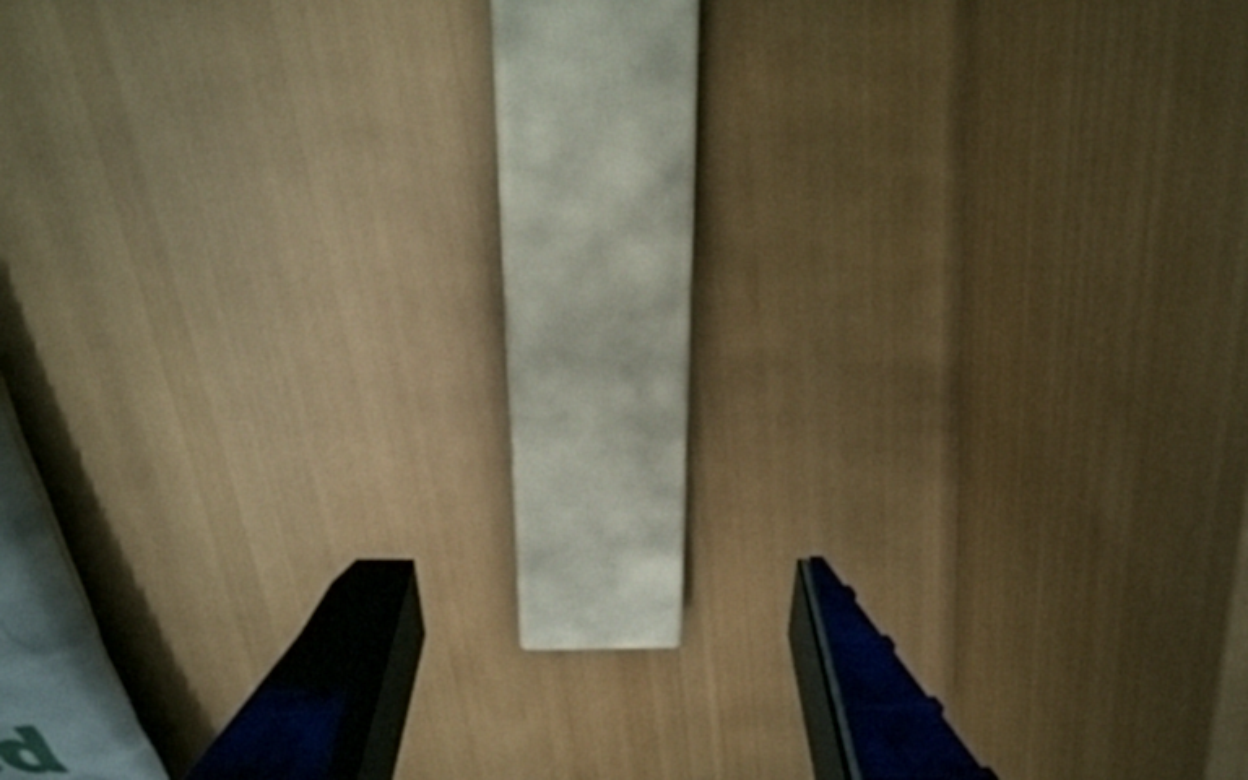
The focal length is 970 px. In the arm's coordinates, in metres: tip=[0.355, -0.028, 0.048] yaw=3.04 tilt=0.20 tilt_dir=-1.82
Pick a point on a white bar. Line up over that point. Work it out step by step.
White bar: pixel (615, 567)
Where the gripper would land: (603, 435)
Error right in the image ≈ 0.002 m
Error up in the image ≈ -0.026 m
Image right, in the arm's axes = (cos(yaw), sin(yaw)) = (cos(3.04), sin(3.04)) = (-0.995, 0.101)
Image up, in the arm's axes = (-sin(yaw), cos(yaw)) = (-0.101, -0.995)
Move = error right × image right + error up × image up = 0.002 × (-0.995, 0.101) + (-0.026) × (-0.101, -0.995) = (0.001, 0.026) m
New position = tip + move = (0.355, -0.028) + (0.001, 0.026) = (0.356, -0.002) m
Length of the move = √(0.001² + 0.026²) = 0.026 m
Lined up before moving (within 0.02 m)? 0.026 ≥ 0.02, so no
